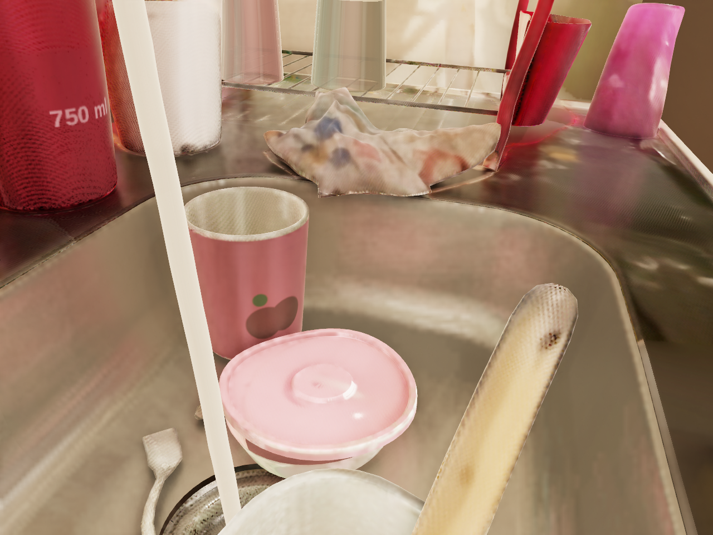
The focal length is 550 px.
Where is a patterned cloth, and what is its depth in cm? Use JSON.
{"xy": [339, 122], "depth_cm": 42.2}
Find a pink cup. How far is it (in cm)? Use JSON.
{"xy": [627, 101], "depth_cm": 56.9}
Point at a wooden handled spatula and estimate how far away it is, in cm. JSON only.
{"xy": [474, 505], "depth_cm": 15.5}
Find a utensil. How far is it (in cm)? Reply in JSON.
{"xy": [155, 445], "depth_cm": 31.5}
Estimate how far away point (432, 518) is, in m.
0.157
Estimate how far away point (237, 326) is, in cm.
36.3
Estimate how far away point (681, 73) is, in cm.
69.1
